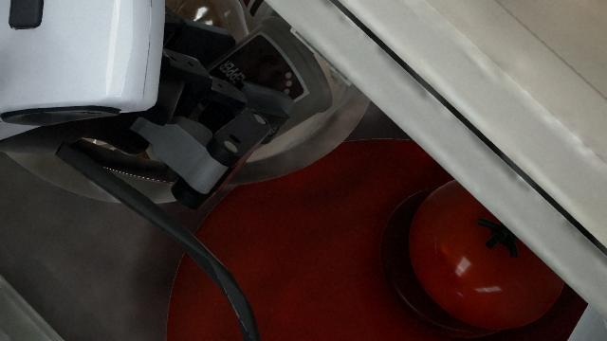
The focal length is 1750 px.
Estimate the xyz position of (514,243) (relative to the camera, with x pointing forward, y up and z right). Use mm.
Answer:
(714, -30, 86)

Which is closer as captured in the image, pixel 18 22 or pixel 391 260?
pixel 18 22

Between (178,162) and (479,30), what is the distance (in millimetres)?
177

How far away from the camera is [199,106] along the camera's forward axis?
673 mm

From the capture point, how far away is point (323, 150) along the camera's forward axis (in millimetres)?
681

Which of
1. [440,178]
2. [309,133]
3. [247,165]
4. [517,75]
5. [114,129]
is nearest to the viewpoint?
[517,75]

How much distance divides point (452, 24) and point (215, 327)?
0.28m

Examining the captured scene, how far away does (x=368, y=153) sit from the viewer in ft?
2.49

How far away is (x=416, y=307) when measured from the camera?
28.30 inches

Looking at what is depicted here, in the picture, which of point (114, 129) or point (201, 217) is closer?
point (114, 129)

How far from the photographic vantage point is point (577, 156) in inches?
16.51

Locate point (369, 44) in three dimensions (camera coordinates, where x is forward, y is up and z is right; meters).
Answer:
(0.447, 0.032, 0.017)

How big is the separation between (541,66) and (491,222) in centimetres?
29.1

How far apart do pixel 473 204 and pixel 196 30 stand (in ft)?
0.46

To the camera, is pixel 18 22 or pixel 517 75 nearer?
pixel 517 75

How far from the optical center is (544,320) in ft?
2.47

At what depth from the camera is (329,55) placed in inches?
18.02

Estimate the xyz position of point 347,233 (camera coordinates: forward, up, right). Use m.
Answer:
(0.744, -0.027, 0.019)

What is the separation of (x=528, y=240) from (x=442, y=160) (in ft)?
0.10

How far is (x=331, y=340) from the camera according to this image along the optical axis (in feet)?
2.32

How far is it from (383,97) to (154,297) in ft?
0.90

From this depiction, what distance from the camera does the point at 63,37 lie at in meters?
0.48

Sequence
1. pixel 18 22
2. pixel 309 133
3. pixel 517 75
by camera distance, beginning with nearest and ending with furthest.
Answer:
pixel 517 75
pixel 18 22
pixel 309 133
